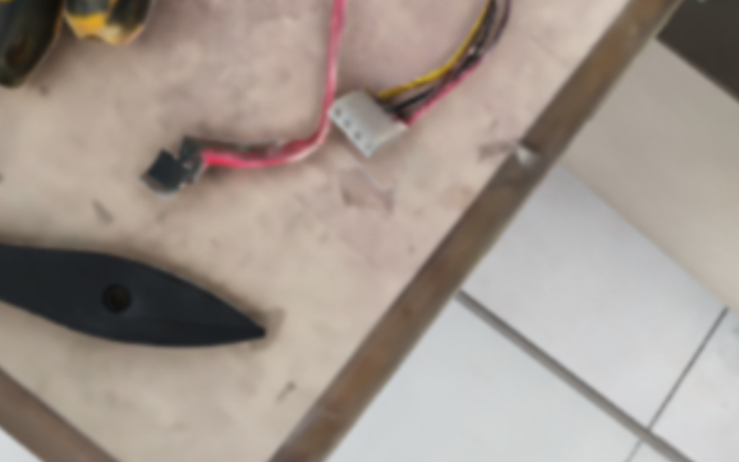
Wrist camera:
Out of the spot at (521,89) and the spot at (6,28), the one further from the camera is the spot at (521,89).
The spot at (521,89) and the spot at (192,67) are 120mm apart.
The camera sees the spot at (489,224) at a depth of 307mm.
The spot at (666,330) and the spot at (6,28) sit about 866mm from each other.
From the look of it, the spot at (192,67) is 294mm from the camera.
